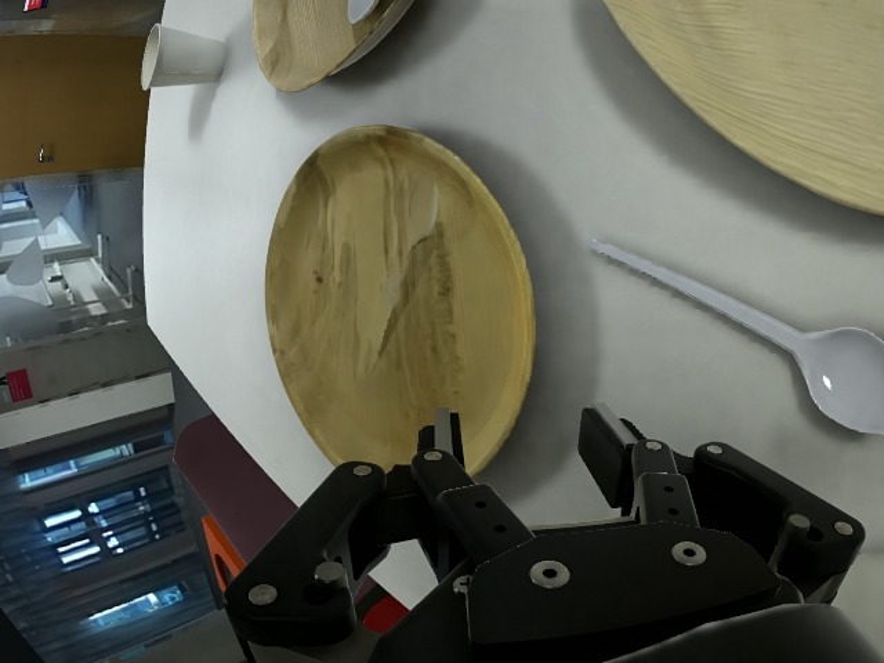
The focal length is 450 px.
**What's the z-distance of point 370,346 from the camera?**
The range from the camera to point 370,346 is 31.9 cm.

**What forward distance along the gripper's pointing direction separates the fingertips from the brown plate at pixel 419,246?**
Projected onto the approach axis, the distance from the fingertips to the brown plate at pixel 419,246 comes to 12.3 cm.

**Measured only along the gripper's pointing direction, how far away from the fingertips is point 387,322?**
The fingertips would draw even with point 387,322 after a forward move of 14.3 cm.

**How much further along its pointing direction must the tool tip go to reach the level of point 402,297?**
Looking down the gripper's axis, the fingertips are behind point 402,297 by 13.3 cm.

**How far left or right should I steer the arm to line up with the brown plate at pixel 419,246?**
The left/right displacement of the brown plate at pixel 419,246 relative to the tool tip is 4.1 cm left.

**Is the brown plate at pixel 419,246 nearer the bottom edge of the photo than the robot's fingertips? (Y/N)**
N.

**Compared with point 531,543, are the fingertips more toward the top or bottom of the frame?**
The fingertips are closer to the top edge than point 531,543.

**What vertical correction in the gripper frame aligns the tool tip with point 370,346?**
In gripper coordinates, the vertical correction needed to align with point 370,346 is 1.1 cm down.

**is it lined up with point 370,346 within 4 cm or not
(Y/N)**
N

